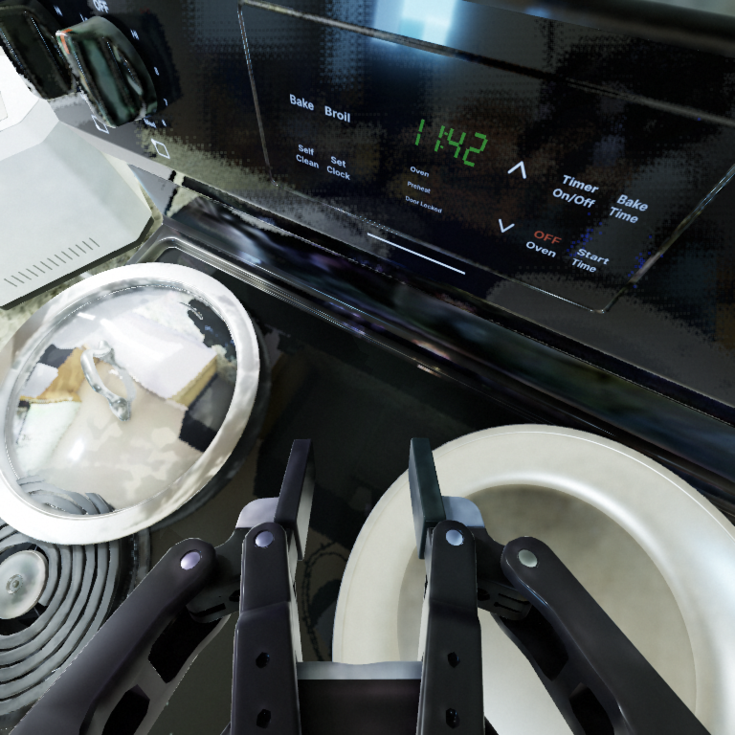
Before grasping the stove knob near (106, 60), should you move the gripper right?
No
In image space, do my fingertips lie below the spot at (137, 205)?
Yes
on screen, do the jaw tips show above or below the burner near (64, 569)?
Above
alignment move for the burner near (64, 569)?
Left: 27.6 cm / down: 22.2 cm
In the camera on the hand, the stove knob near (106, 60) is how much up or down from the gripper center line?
Up: 15.6 cm
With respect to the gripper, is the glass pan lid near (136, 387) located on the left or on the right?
Left
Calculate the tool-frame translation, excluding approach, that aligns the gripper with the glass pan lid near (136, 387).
Left: 24.1 cm / down: 10.4 cm
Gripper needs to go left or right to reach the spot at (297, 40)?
Left
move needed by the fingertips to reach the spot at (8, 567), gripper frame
Left: 33.3 cm / down: 22.5 cm / forward: 7.9 cm
